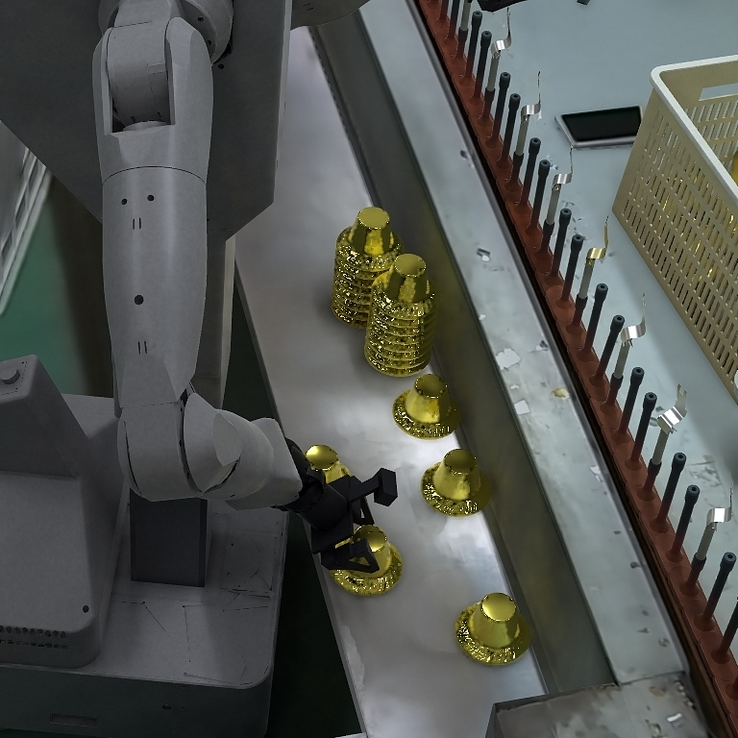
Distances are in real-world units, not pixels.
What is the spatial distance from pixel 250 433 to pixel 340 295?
2.562ft

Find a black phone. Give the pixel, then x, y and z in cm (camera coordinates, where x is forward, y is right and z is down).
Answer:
(616, 125), at (305.1, 39.8, -39.1)

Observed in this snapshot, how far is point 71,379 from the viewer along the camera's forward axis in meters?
3.738

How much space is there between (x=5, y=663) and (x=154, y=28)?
4.178 ft

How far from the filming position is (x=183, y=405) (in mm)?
2053

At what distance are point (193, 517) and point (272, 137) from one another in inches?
32.68

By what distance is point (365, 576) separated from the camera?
2619 millimetres

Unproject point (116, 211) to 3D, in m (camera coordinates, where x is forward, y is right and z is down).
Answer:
(2.050, -0.272, -0.170)

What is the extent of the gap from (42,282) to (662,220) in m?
1.572

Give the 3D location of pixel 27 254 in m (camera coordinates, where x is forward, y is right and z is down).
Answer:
(3.960, -0.712, -0.240)

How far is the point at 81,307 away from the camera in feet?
12.700

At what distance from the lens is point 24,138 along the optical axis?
2394 millimetres

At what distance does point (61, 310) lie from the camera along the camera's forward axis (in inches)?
151.93

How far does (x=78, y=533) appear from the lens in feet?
9.694

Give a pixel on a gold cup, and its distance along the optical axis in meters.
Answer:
(502,639), 2.555 meters

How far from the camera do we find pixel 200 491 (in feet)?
6.760

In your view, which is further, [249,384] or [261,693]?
[249,384]

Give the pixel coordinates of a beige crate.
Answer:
[668, 100]

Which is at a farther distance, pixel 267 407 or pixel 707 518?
pixel 267 407

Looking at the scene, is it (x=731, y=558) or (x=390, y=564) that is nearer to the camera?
(x=731, y=558)
